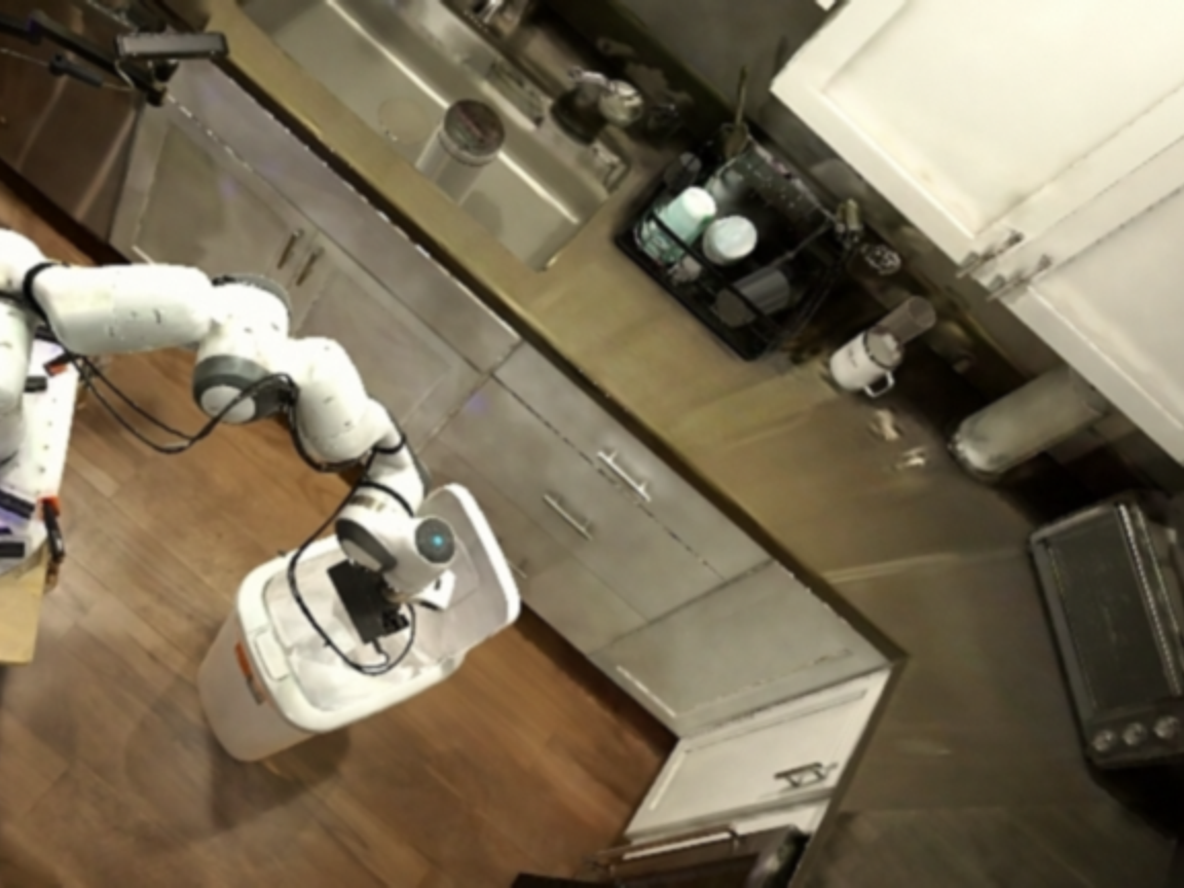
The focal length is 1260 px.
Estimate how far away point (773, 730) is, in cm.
252.3
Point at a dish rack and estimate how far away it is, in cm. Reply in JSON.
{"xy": [743, 301], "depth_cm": 225.0}
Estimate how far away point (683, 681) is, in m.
2.724
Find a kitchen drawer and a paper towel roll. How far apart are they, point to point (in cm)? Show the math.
Kitchen drawer: at (578, 486), depth: about 244.8 cm
Paper towel roll: at (1028, 422), depth: about 228.8 cm
Offset across the image: about 80.8 cm
Depth offset = 244.8 - 228.8 = 16.0 cm
Distance = sqrt(offset across the image^2 + depth offset^2) = sqrt(80.8^2 + 16.0^2) = 82.4 cm
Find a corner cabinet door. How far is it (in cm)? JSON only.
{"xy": [767, 775], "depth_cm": 239.4}
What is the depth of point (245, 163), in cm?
235.6
